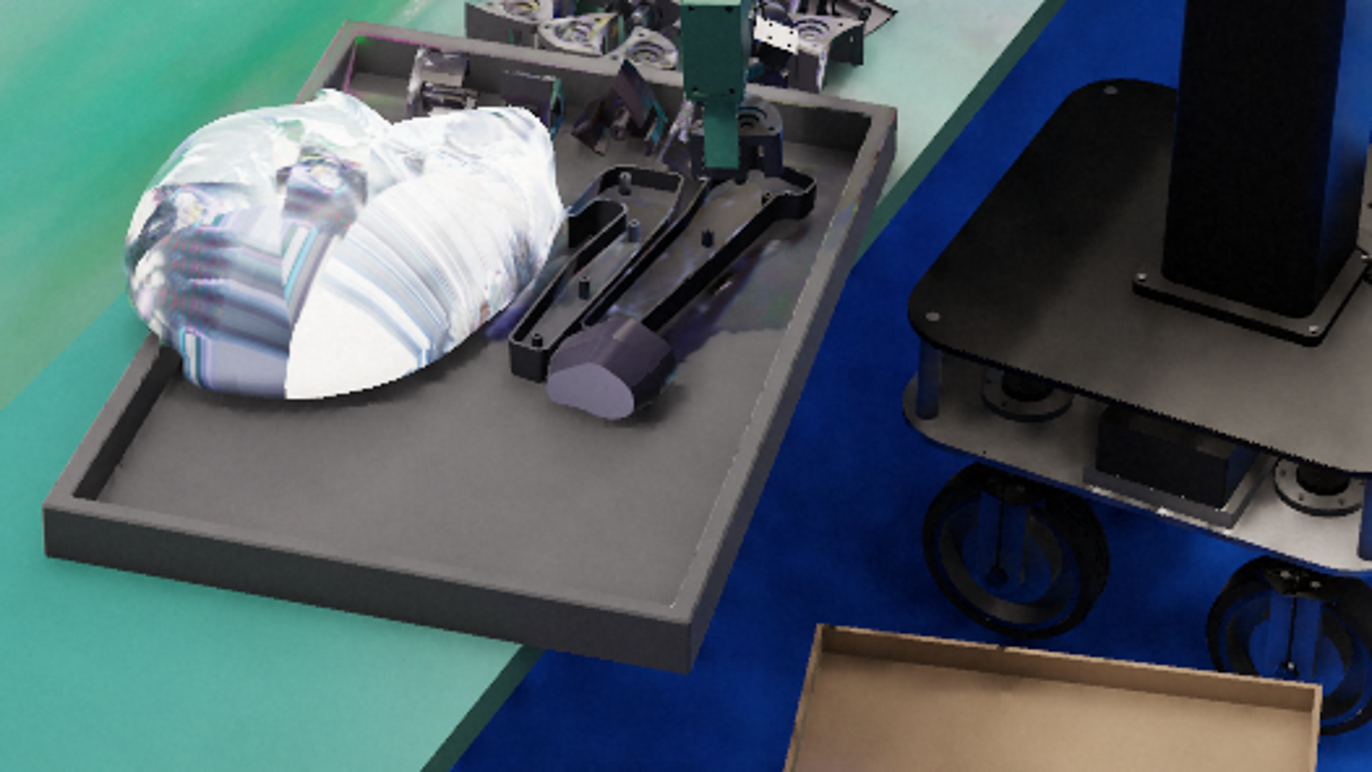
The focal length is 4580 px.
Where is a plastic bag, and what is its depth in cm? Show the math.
Location: (423, 230)
Edge pixels: (125, 277), (560, 201)
Apparent size = √((560 - 125)² + (277 - 201)²) = 442 px
Actual size ≈ 33.2 cm
Distance = focal length × actual size / apparent size = 4580 × 33.2 / 442 = 344.0 cm
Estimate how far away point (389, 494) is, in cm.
319.9
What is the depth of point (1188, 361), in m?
3.915
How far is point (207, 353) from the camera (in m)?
3.247
